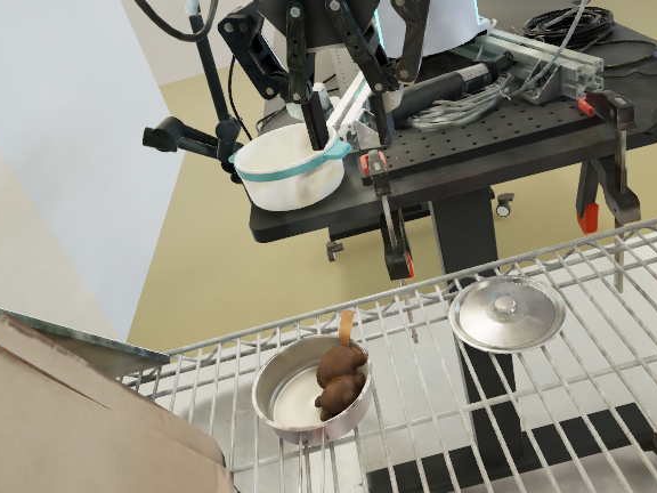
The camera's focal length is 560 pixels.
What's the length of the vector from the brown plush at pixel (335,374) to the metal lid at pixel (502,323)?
14.9 cm.
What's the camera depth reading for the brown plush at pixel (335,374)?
43.9 cm.
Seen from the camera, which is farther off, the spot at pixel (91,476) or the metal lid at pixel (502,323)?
The metal lid at pixel (502,323).
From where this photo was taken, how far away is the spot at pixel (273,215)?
66.7 cm.
